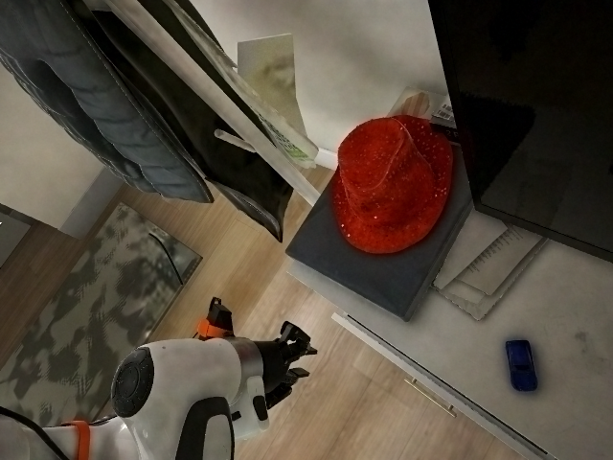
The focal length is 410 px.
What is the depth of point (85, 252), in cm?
219.8
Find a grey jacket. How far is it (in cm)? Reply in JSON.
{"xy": [84, 107], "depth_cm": 67.2}
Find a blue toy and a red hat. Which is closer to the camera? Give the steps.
Blue toy: pixel (524, 372), depth ≈ 56.1 cm
Red hat: pixel (381, 197), depth ≈ 65.5 cm
Compare the depths: 56.1 < 65.5
Closer: blue toy
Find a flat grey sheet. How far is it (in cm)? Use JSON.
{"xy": [476, 310], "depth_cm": 63.0}
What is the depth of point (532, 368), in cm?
55.9
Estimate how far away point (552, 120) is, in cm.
39.5
